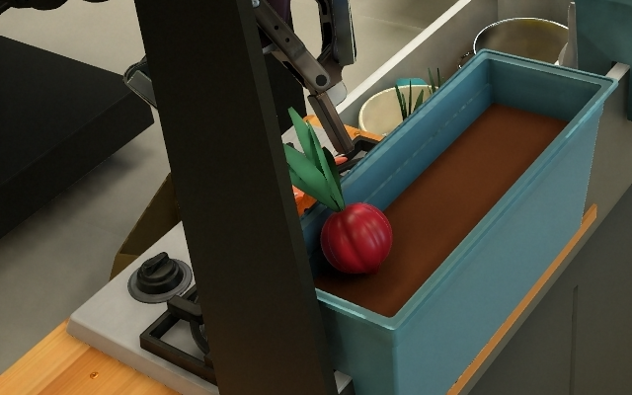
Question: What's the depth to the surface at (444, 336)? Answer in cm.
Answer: 62.2cm

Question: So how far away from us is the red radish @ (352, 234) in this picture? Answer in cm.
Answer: 60.4cm

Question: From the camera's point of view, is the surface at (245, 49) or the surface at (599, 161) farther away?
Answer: the surface at (599, 161)

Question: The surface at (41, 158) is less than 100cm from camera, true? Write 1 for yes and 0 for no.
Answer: 0

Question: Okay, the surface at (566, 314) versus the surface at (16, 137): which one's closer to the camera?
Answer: the surface at (566, 314)

